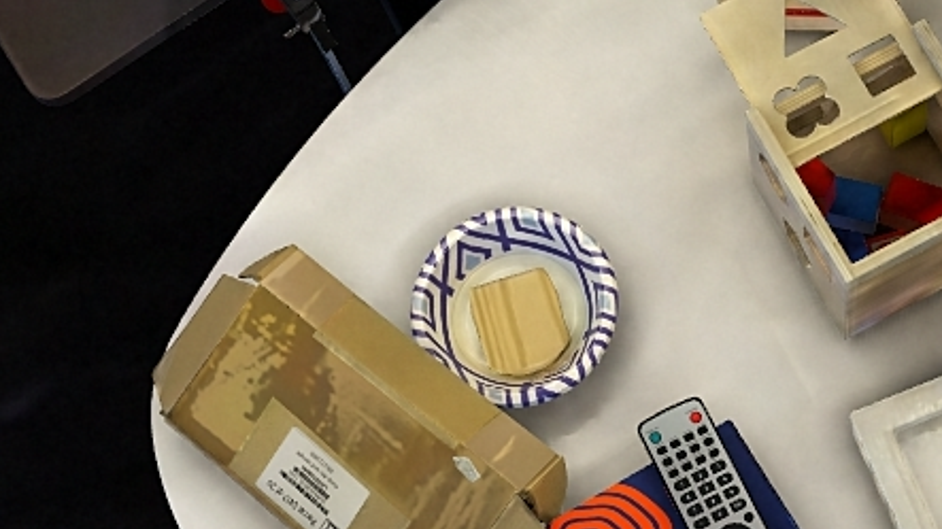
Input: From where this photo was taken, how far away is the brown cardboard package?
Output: 5.1 ft
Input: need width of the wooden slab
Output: 0.2 ft
